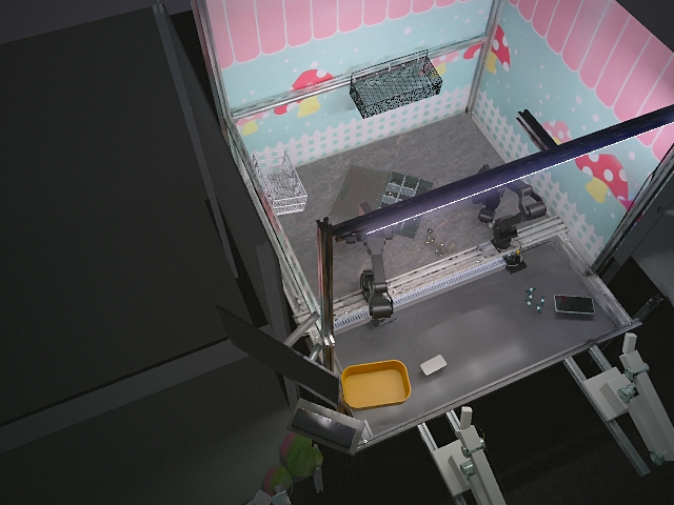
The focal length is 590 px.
Estimate, in the real 3D scene, the distance from the black wire basket at column 435, row 88 to the point at column 331, row 142. In m, please. Roughly is fine. Tell me briefly. Answer: My estimate is 0.6 metres.
Is the black wire basket at column 435, row 88 more than 4.6 metres from where the picture was taken? (Y/N) Answer: N
Estimate depth: the point at column 261, row 21. In m, please. Roughly is fine. Tell me briefly. Answer: I'd say 2.1 metres.
i need the depth for the white wire basket at column 292, row 173
In m, please. Roughly is fine. Tell me briefly. Answer: Roughly 2.2 metres from the viewpoint.
How far away from the viewer does the phone at column 578, row 304 sit? In m, please. Roughly is fine. Tell me briefly. Answer: Approximately 2.3 metres.
What is the depth value of the yellow tray at column 362, row 382? In m, please. Roughly is fine. Tell me briefly. Answer: 2.2 metres from the camera.
Given 2 metres, is the point at column 413, row 58 nearer the camera than that? (Y/N) Answer: N
what is distance of the point at column 380, row 153 to the camera
In m, please. Roughly is fine. Tell me briefly. Answer: 2.8 metres or so.
